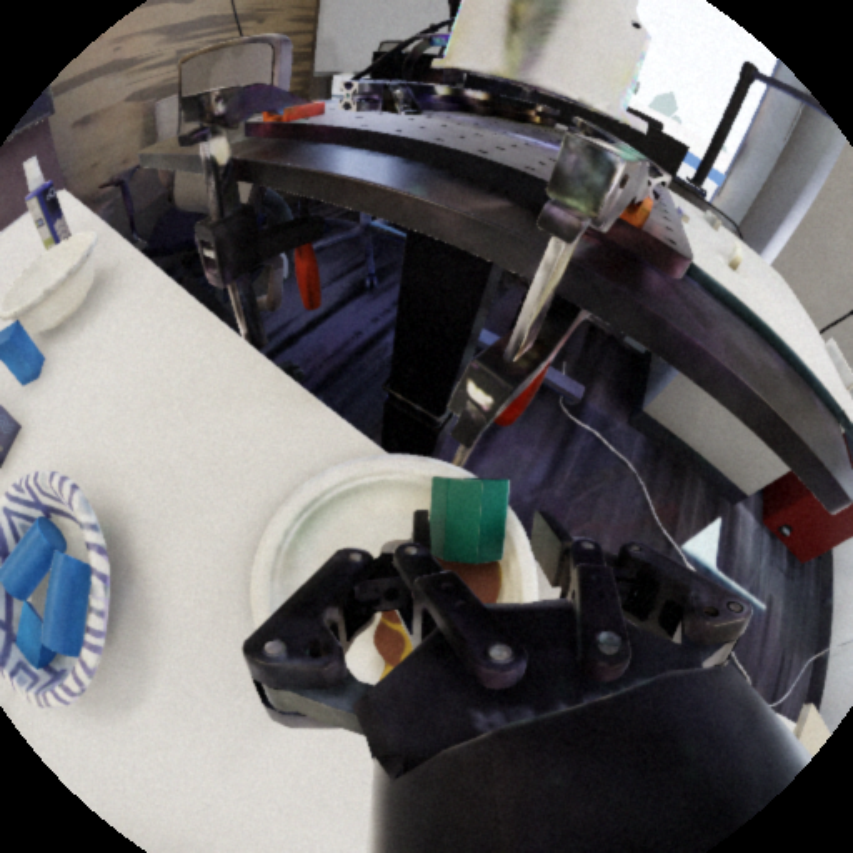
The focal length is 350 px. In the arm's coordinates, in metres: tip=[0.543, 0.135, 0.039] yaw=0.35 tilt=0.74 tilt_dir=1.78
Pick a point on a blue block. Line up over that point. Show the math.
Blue block: at (35, 357)
Going straight down, the gripper lands at: (462, 541)
Offset right in the picture ~ -0.425 m
Offset up in the picture ~ 0.109 m
Picture right, in the arm's axes = (cos(yaw), sin(yaw)) = (cos(0.35), sin(0.35)) = (0.939, 0.343)
Picture up, in the arm's axes = (-sin(yaw), cos(yaw)) = (-0.343, 0.939)
Move = offset right * picture right + offset up * picture up = -0.425 * (0.939, 0.343) + 0.109 * (-0.343, 0.939) = (-0.436, -0.043) m
Target = tip + move = (0.543, 0.135) + (-0.436, -0.043) = (0.107, 0.092) m
Distance to move = sqrt((-0.436)**2 + (-0.043)**2) = 0.438 m
Lined up before the move (within 0.02 m)? 0.438 >= 0.02, so no
